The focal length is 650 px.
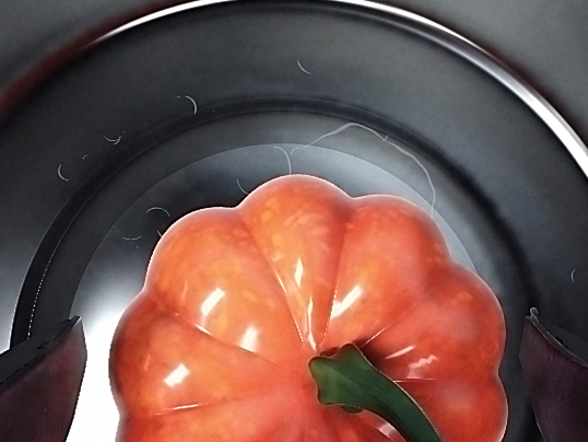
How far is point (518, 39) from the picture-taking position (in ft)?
0.539

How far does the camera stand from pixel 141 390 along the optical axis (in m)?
0.112

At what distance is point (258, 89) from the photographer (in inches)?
6.89

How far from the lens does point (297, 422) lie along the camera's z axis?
11.2 centimetres

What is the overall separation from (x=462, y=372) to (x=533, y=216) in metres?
0.073

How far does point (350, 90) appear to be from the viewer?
0.575 feet

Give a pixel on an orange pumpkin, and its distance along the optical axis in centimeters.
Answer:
(321, 348), 11.5 centimeters

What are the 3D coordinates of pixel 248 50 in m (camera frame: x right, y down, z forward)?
(-0.012, -0.046, 0.177)

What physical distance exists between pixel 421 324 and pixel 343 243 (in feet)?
0.064

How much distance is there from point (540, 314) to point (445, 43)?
7.7 centimetres

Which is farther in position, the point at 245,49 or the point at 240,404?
the point at 245,49

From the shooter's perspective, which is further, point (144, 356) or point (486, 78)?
point (486, 78)

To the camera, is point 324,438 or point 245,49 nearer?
point 324,438

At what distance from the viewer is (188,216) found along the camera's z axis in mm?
127

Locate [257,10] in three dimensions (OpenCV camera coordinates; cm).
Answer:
(-1.0, -5.7, 17.8)

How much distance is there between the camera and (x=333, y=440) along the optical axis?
11.1 centimetres

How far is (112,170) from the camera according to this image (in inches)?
6.75
